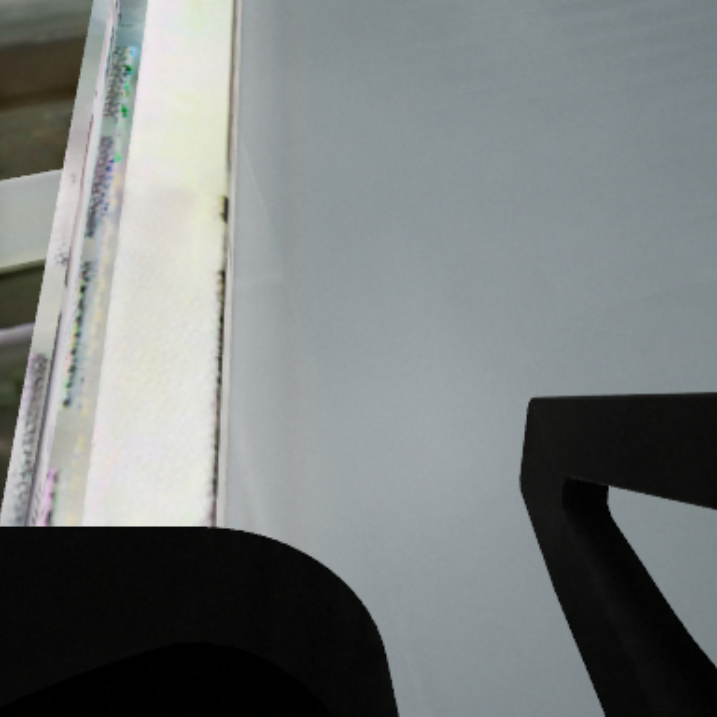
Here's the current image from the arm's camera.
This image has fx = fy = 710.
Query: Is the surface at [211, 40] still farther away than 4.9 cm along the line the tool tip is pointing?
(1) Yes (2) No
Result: 1
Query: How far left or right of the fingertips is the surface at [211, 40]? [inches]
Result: 0.5 in to the left.
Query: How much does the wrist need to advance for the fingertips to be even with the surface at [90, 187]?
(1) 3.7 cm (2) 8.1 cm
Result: 2
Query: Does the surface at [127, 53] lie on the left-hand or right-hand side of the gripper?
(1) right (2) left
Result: 2
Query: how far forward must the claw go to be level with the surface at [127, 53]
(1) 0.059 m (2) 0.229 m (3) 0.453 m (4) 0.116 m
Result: 4
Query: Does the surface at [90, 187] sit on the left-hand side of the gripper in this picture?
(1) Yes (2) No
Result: 1
